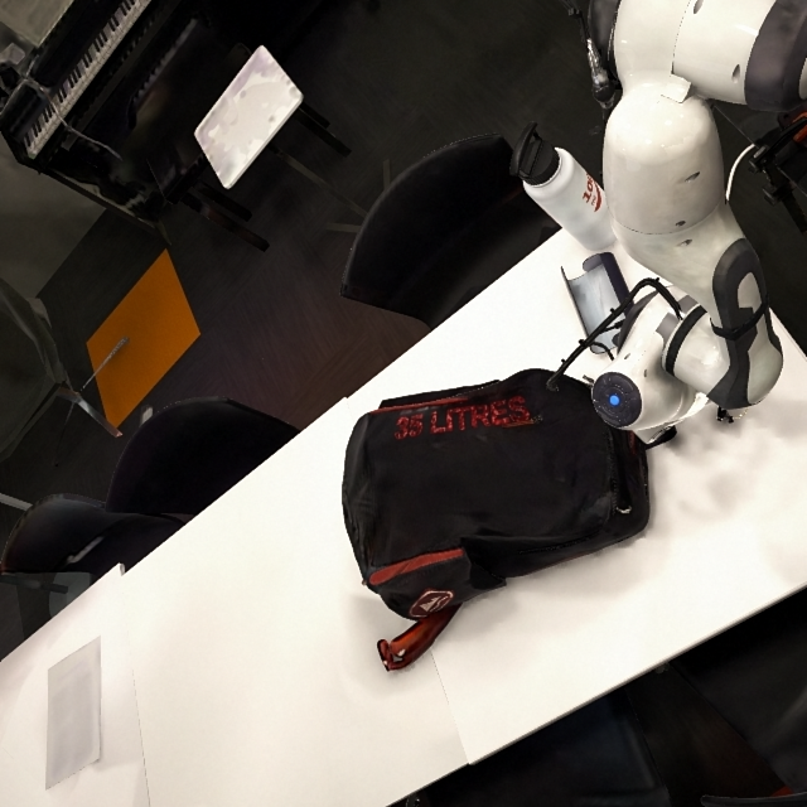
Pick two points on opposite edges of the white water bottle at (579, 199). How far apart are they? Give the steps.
Real size ≈ 8.8 cm
Endpoints: (557, 222), (596, 183)
Size in pixels = √((596 - 557)² + (222 - 183)²) = 55 px
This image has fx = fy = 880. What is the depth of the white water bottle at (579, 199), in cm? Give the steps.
Depth = focal length × real size / size in pixels = 880 × 8.8 / 55 = 140.8 cm
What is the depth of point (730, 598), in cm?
124.2
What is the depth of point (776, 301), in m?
2.10
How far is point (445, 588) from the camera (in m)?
1.41
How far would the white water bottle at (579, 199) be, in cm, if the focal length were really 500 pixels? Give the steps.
Depth = focal length × real size / size in pixels = 500 × 8.8 / 55 = 80.0 cm
